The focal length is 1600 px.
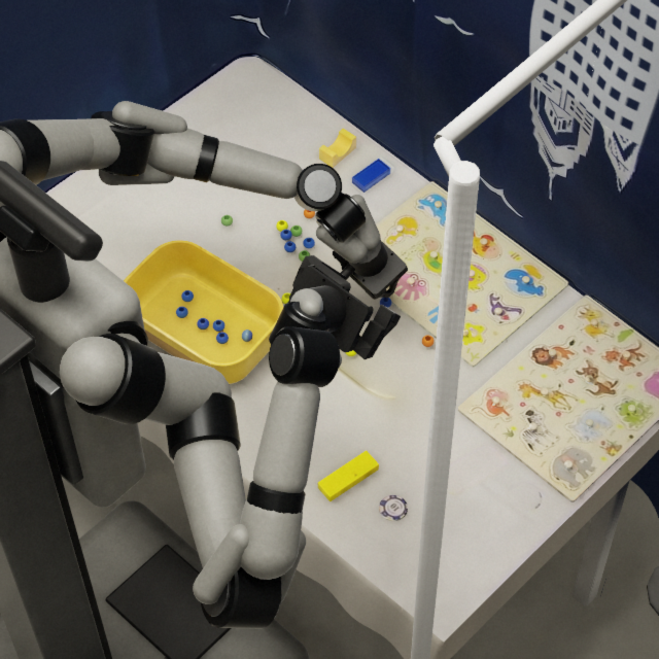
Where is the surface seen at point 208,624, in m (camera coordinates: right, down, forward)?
(-0.208, 0.508, 2.759)

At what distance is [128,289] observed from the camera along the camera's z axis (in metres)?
1.908

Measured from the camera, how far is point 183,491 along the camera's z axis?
191.0 cm

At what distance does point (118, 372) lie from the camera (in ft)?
5.970

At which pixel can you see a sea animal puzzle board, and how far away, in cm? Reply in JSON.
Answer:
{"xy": [509, 254], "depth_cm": 253.6}

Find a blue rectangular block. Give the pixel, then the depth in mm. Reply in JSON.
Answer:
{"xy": [371, 174], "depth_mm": 2624}

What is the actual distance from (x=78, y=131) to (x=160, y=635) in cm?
103.3

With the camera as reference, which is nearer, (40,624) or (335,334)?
(335,334)

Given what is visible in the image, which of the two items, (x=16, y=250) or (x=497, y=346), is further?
(x=497, y=346)

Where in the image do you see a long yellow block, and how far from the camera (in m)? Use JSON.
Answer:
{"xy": [350, 478], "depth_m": 2.291}

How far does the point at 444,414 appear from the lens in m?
1.400

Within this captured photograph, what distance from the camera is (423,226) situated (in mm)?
2572

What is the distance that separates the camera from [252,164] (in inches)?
87.00

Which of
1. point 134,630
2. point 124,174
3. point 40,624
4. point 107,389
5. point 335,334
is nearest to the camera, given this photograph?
point 107,389

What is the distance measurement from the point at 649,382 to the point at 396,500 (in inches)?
16.94

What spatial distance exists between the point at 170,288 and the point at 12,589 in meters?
0.543

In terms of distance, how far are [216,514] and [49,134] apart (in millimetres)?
532

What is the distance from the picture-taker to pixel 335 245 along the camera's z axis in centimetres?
227.8

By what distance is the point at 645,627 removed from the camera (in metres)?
2.971

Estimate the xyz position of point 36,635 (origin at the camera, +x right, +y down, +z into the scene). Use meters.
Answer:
(-0.425, 0.445, 2.325)
